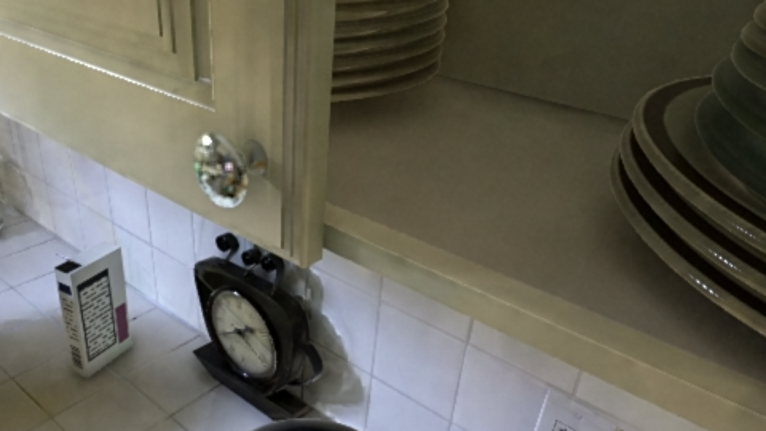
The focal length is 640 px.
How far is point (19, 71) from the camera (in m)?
0.43
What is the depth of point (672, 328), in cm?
24.5
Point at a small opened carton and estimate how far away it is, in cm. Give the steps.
Pixel: (96, 291)
Edges: (62, 315), (127, 304)
Span in pixels = √((127 − 62)² + (315 − 304)²) = 66 px
Actual span ≈ 9.6 cm
Depth = focal length × actual span ÷ span in pixels = 640 × 9.6 ÷ 66 = 93.1 cm
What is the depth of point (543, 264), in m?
0.28
